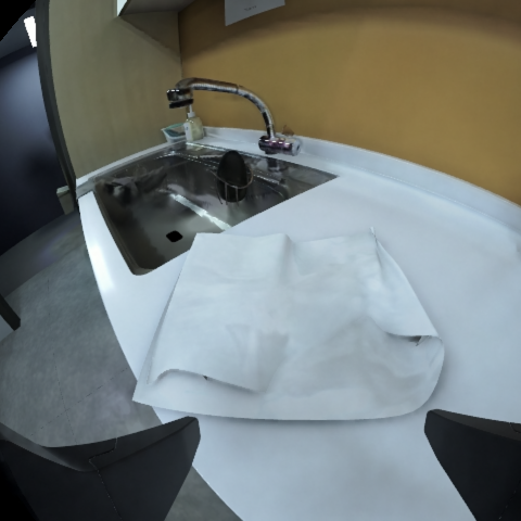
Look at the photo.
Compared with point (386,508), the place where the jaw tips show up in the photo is higher.
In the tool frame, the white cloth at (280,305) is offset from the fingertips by 0.02 meters to the left, 0.04 meters up and 0.16 meters forward.
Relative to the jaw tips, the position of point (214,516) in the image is lower.
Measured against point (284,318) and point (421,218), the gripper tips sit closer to point (284,318).
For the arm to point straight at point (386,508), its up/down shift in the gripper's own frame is 0.10 meters down.
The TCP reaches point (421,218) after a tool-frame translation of 0.21 meters to the right, 0.17 meters up and 0.31 meters forward.
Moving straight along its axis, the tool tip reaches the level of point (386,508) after 0.04 meters.
